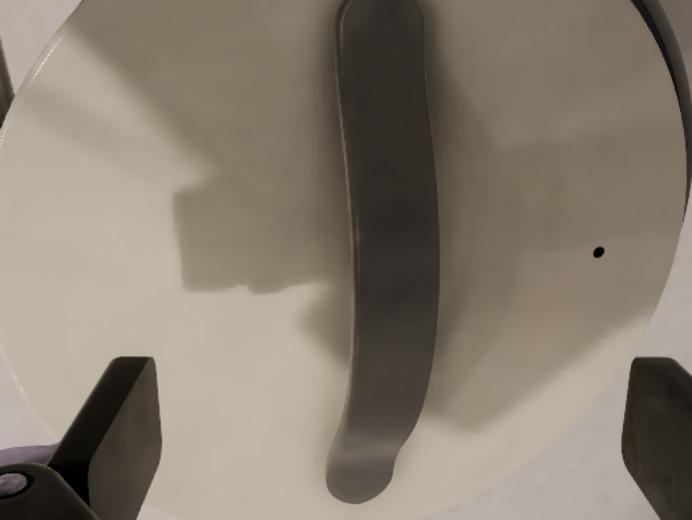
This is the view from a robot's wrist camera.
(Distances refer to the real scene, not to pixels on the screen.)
Q: How long would a straight line from point (x=59, y=37) to point (x=268, y=419) be? Spell it out.
A: twelve centimetres
Q: distance from camera to point (x=157, y=508)? Spell it out.
A: twenty-three centimetres
Q: What is the distance between the camera and point (x=23, y=500)? Spell it out.
A: eight centimetres
Q: Which is nearer in depth, point (x=47, y=438) or point (x=359, y=121)?
A: point (x=359, y=121)
Q: For this image, determine the depth of point (x=149, y=419). Spell it out.
A: thirteen centimetres
Q: Do you think point (x=268, y=419) or point (x=59, y=37) is closer to the camera?
A: point (x=59, y=37)
Q: Between point (x=149, y=419) and point (x=23, y=500), how far is it? Spell it out.
A: four centimetres
